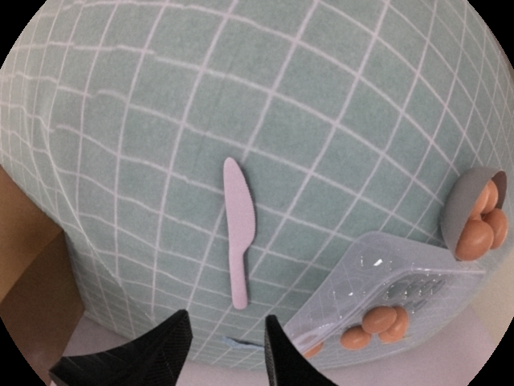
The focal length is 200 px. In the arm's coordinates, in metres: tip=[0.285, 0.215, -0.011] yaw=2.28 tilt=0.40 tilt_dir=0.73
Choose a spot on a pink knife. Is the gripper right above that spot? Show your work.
Pink knife: at (241, 215)
Spot straight below the gripper: (236, 240)
Error right in the picture: about 0.005 m
Error up in the picture: about 0.024 m
Picture right, in the arm's axes = (cos(yaw), sin(yaw)) = (cos(2.28), sin(2.28)) = (-0.651, 0.759)
Picture up, in the arm's axes = (-sin(yaw), cos(yaw)) = (-0.759, -0.651)
Move = error right * picture right + error up * picture up = 0.005 * (-0.651, 0.759) + 0.024 * (-0.759, -0.651) = (-0.021, -0.012) m
Target = tip + move = (0.285, 0.215) + (-0.021, -0.012) = (0.264, 0.203) m
Distance to move = sqrt((-0.021)^2 + (-0.012)^2) = 0.024 m
Lined up (within 0.02 m)? 0.024 >= 0.02, so no
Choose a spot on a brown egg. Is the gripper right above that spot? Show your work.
Brown egg: at (474, 238)
Spot straight below the gripper: (236, 240)
Error right in the picture: about 0.223 m
Error up in the picture: about 0.018 m
Picture right, in the arm's axes = (cos(yaw), sin(yaw)) = (cos(2.28), sin(2.28)) = (-0.651, 0.759)
Picture up, in the arm's axes = (-sin(yaw), cos(yaw)) = (-0.759, -0.651)
Move = error right * picture right + error up * picture up = 0.223 * (-0.651, 0.759) + 0.018 * (-0.759, -0.651) = (-0.159, 0.158) m
Target = tip + move = (0.285, 0.215) + (-0.159, 0.158) = (0.126, 0.373) m
Distance to move = sqrt((-0.159)^2 + 0.158^2) = 0.224 m
Lined up (within 0.02 m)? 0.224 >= 0.02, so no
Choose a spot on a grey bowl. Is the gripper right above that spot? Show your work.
Grey bowl: at (459, 211)
Spot straight below the gripper: (236, 240)
Error right in the picture: about 0.209 m
Error up in the picture: about 0.035 m
Picture right, in the arm's axes = (cos(yaw), sin(yaw)) = (cos(2.28), sin(2.28)) = (-0.651, 0.759)
Picture up, in the arm's axes = (-sin(yaw), cos(yaw)) = (-0.759, -0.651)
Move = error right * picture right + error up * picture up = 0.209 * (-0.651, 0.759) + 0.035 * (-0.759, -0.651) = (-0.163, 0.136) m
Target = tip + move = (0.285, 0.215) + (-0.163, 0.136) = (0.122, 0.351) m
Distance to move = sqrt((-0.163)^2 + 0.136^2) = 0.212 m
Lined up (within 0.02 m)? 0.212 >= 0.02, so no
